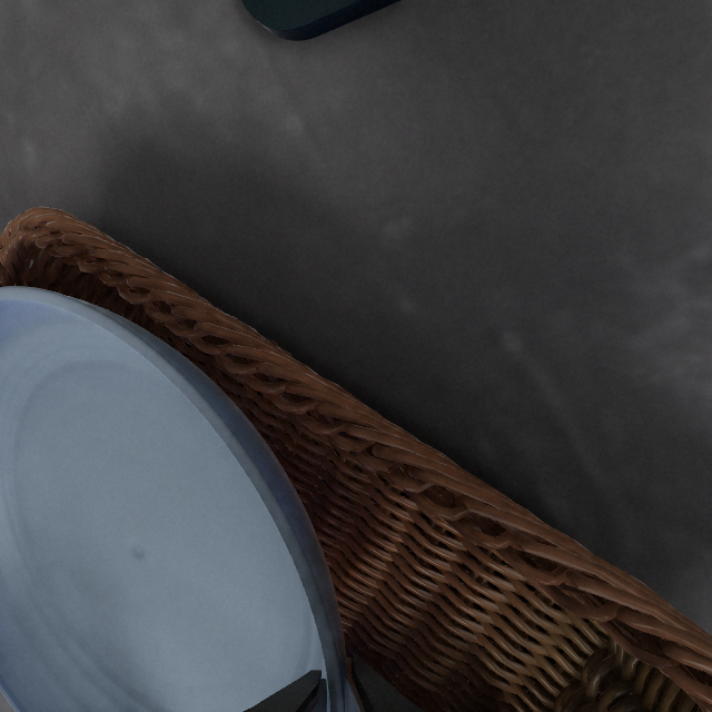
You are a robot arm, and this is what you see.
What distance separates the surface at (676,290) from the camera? 15 centimeters
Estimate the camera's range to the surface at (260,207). 21 centimeters
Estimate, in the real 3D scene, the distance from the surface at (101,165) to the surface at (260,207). 9 centimeters
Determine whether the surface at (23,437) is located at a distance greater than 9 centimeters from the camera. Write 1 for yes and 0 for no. 1
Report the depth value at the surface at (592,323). 17 centimeters
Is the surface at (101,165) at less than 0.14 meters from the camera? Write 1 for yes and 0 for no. 0
